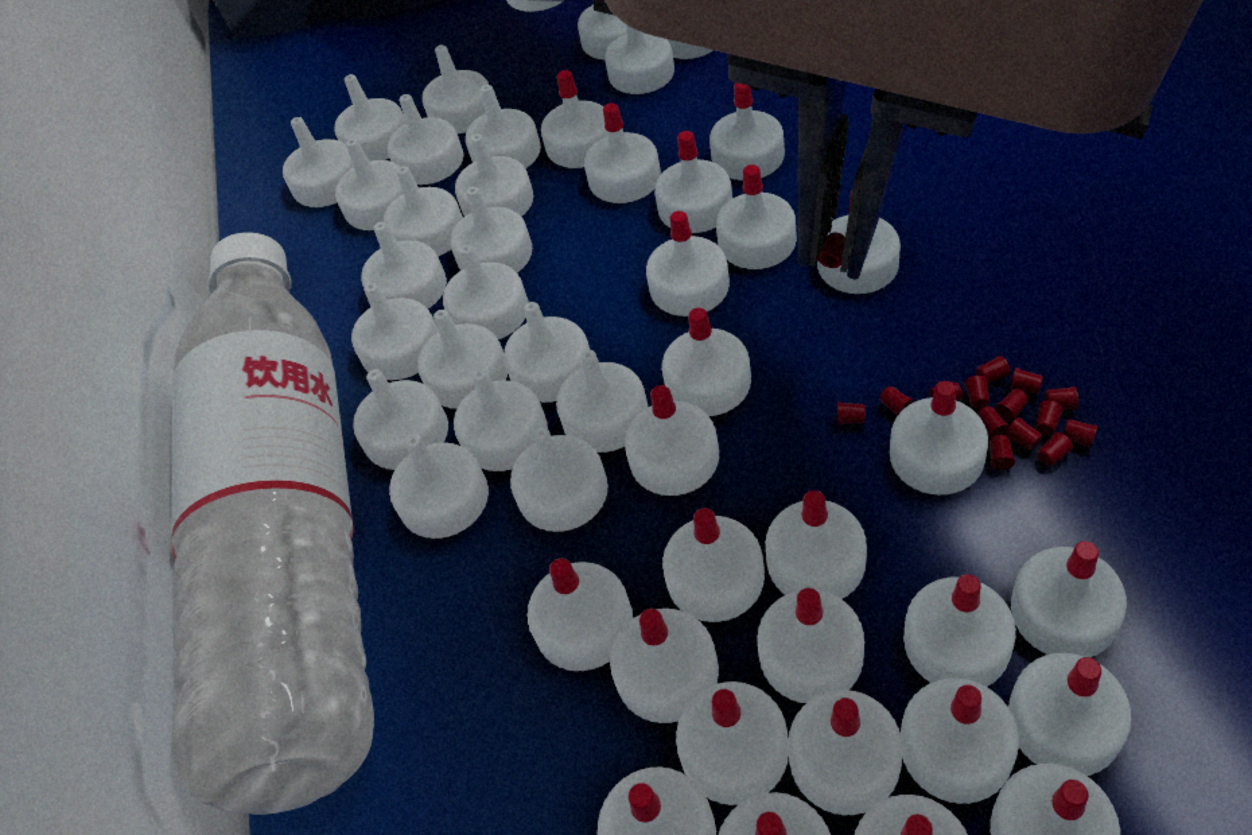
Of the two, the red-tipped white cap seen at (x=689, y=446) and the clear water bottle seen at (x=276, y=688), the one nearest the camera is the clear water bottle.
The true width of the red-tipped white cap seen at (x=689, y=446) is 3.2 cm.
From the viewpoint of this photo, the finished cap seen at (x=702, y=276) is 43.2 cm away.
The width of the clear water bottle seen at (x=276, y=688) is 5.6 cm.
